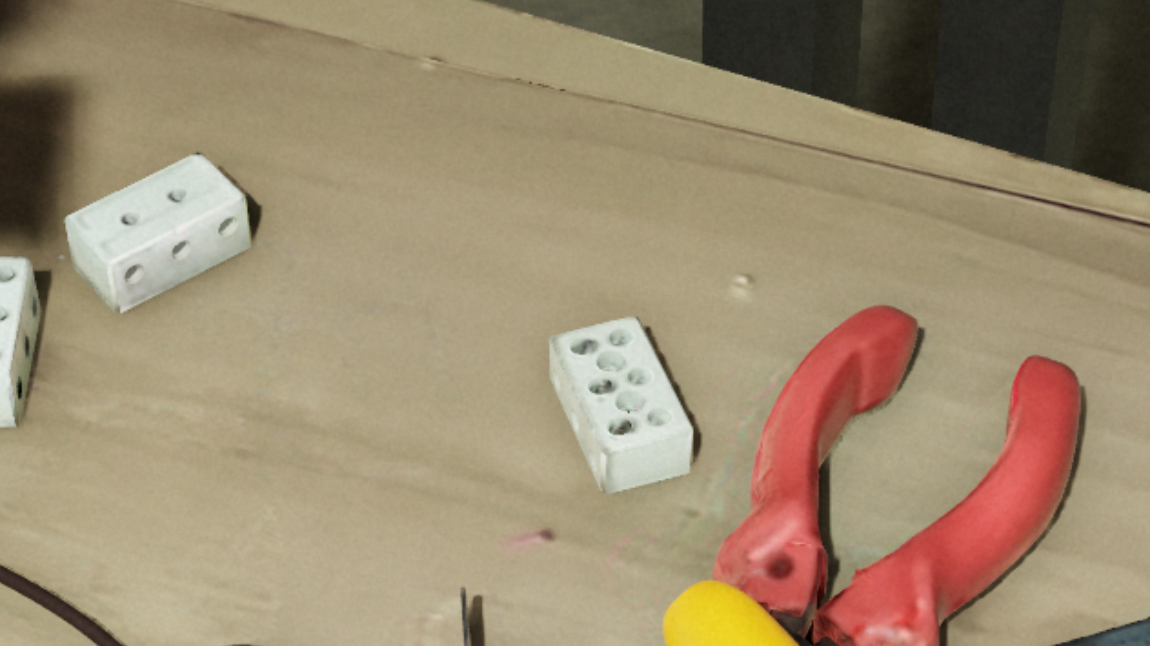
Query: Does the white block at x=186, y=202 surpass 6 cm in width? Return a boolean.
Result: False
Query: real length of the white block at x=186, y=202 in centimetres? Number only.
Result: 4.3
